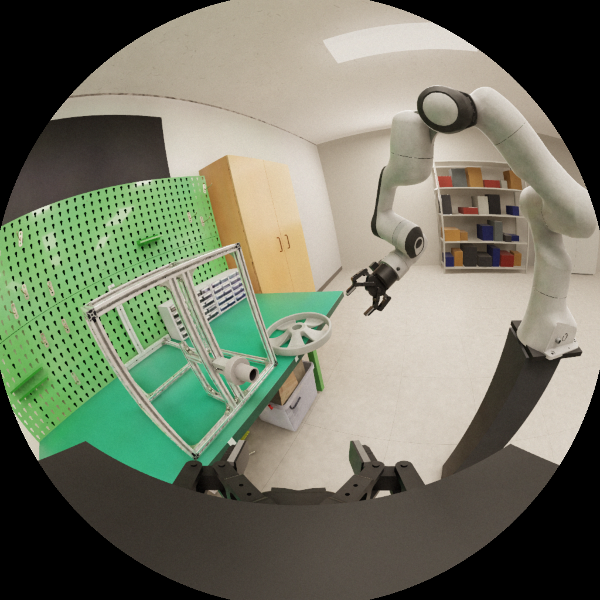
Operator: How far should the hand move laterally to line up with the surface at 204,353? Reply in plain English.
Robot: Just about 234 mm left.
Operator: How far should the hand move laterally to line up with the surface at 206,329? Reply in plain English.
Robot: Just about 226 mm left.
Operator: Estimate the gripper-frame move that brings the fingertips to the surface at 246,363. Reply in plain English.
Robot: Measured from the fingertips in the gripper frame, the surface at 246,363 lies 126 mm left, 23 mm up and 326 mm forward.
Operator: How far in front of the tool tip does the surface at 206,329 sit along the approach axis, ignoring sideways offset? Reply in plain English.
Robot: About 315 mm along the axis.
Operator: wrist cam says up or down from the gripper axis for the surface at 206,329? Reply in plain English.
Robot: Shift up, then it points at the surface at 206,329.
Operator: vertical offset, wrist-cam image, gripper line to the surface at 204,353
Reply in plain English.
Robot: The surface at 204,353 is 41 mm up.
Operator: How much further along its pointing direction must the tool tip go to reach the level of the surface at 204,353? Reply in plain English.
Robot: Approx. 320 mm.
